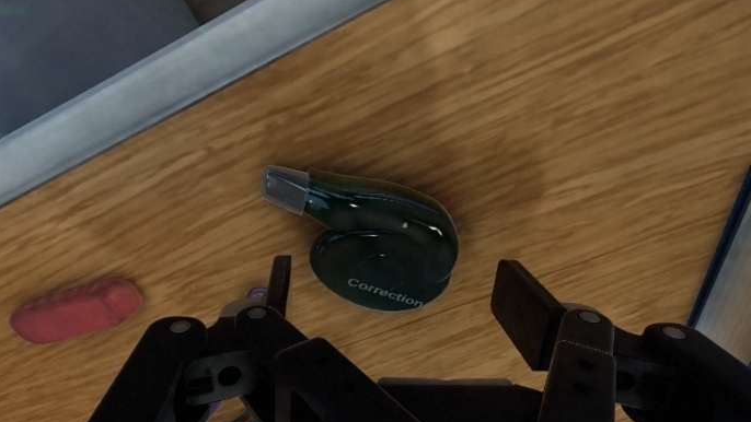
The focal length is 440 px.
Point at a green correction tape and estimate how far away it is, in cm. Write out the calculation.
Position in the image: (389, 253)
Edge pixels: (345, 300), (366, 178)
Span in the image = √((366 − 345)² + (300 − 178)²) = 124 px
Real span ≈ 5.1 cm
Distance from the camera = focal length × real span ÷ span in the image = 440 × 5.1 ÷ 124 = 18.1 cm
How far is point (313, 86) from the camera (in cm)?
15.4
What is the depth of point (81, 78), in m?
0.416
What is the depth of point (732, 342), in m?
0.204
